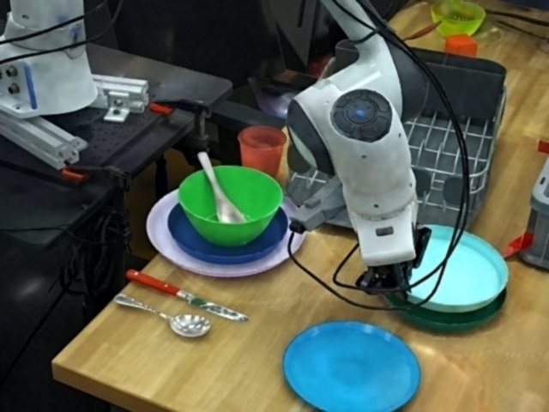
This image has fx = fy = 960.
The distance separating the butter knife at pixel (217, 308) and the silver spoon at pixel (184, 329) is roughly 0.2 feet.
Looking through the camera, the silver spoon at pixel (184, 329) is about 4.3 feet away.
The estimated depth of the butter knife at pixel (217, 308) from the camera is 4.4 feet.
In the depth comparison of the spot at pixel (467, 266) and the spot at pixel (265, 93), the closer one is the spot at pixel (467, 266).
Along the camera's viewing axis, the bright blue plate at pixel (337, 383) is 4.0 feet out.
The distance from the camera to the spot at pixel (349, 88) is 3.7 feet.
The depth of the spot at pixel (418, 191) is 4.7 feet.
